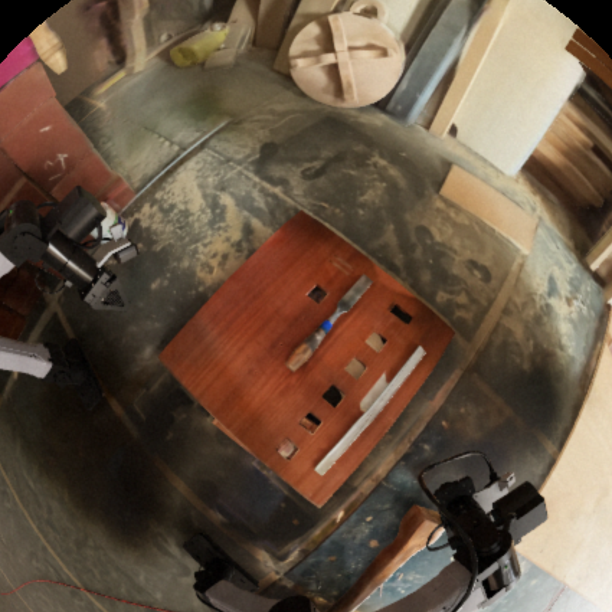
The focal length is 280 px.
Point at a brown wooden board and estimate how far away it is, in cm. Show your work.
Position in the image: (241, 356)
Edges: (226, 280), (391, 425)
Size in the image = √((391 - 226)² + (425 - 280)²) = 220 px
Physical size ≈ 47.4 cm
Depth = focal length · physical size / size in the image = 280 · 47.4 / 220 = 60.3 cm
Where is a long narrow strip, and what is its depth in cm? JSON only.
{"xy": [390, 388], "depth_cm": 55.9}
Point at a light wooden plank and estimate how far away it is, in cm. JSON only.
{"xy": [465, 199], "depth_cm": 67.7}
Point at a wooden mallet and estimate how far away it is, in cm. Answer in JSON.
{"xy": [393, 559], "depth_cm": 45.7}
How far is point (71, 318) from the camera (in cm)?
62.7
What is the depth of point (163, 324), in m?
0.62
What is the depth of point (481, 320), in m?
0.62
